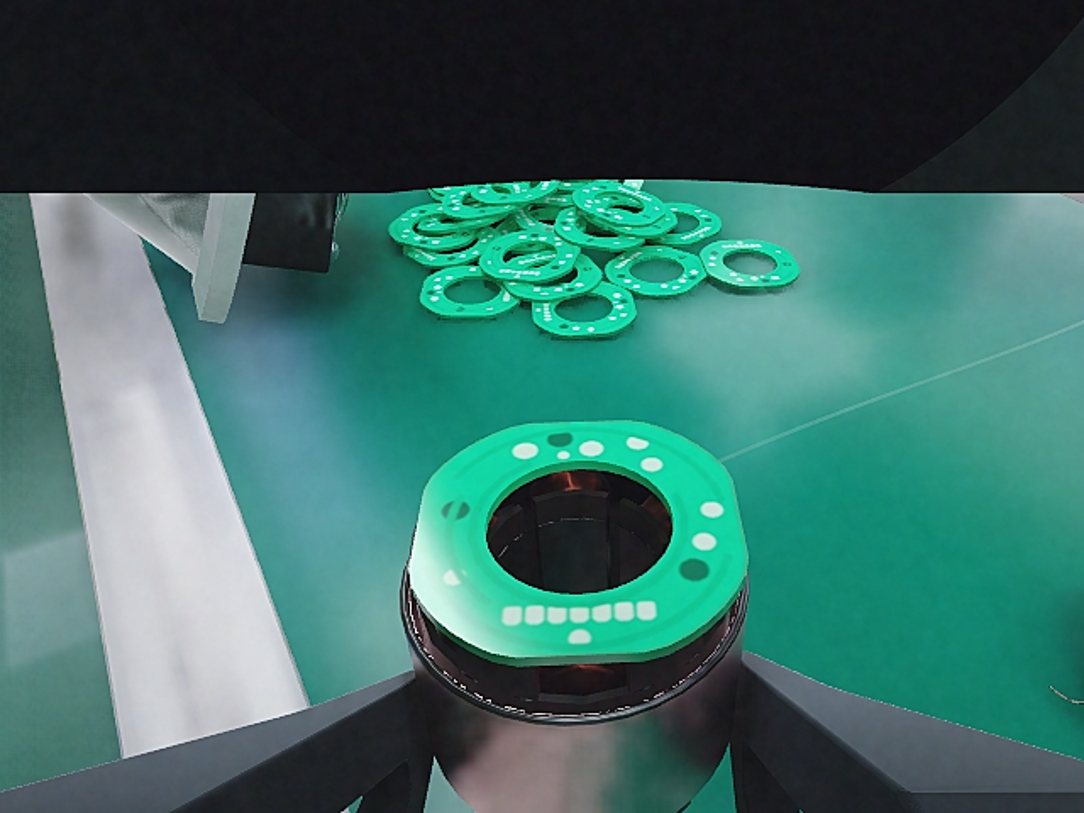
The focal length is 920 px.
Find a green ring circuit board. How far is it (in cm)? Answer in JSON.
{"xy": [652, 605], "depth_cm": 10.4}
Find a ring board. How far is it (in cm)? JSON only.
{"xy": [617, 322], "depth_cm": 35.2}
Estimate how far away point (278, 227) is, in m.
0.323
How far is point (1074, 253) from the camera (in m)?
0.404
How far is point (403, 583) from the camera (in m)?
0.118
